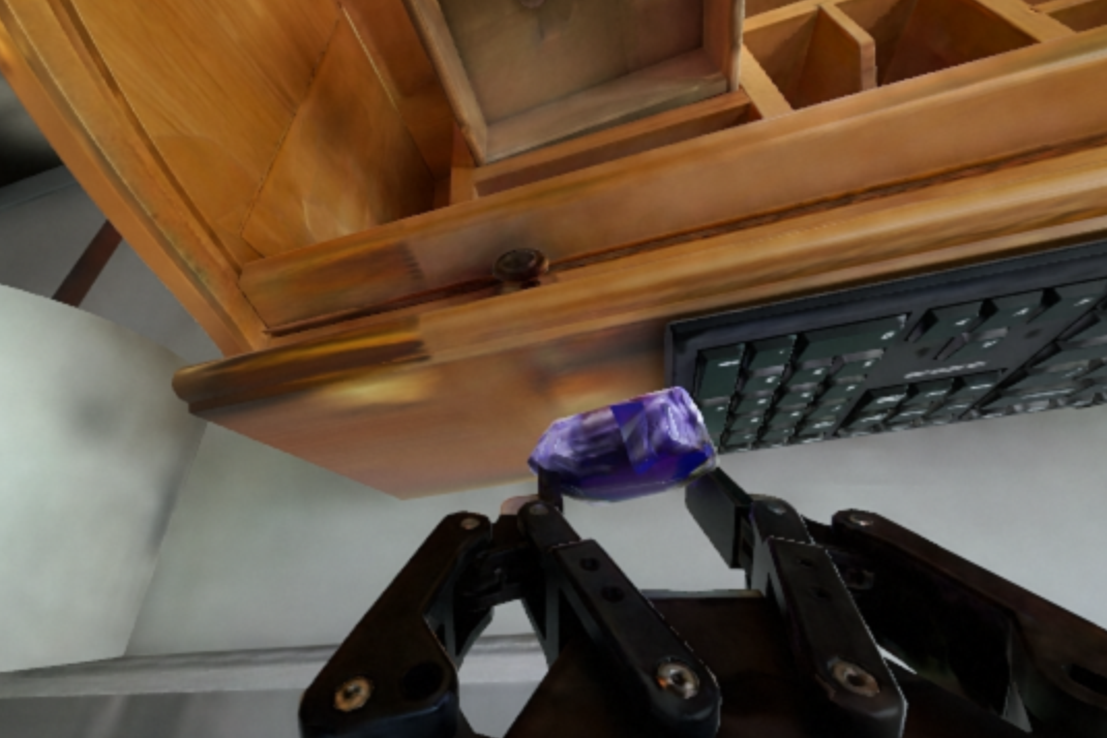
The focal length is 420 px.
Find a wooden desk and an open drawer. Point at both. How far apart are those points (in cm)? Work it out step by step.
Wooden desk: pixel (611, 211), depth ≈ 19.4 cm
Open drawer: pixel (561, 69), depth ≈ 32.6 cm
Gap across the image ≈ 15.4 cm
Depth gap = 32.6 - 19.4 = 13.2 cm
Straight-line distance = sqrt(gap across the image^2 + depth gap^2) = sqrt(15.4^2 + 13.2^2) = 20.3 cm
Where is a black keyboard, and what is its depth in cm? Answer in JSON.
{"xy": [1054, 348], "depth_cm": 17.7}
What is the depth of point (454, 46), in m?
0.307
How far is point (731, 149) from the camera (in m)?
0.178
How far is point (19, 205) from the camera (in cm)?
124.4
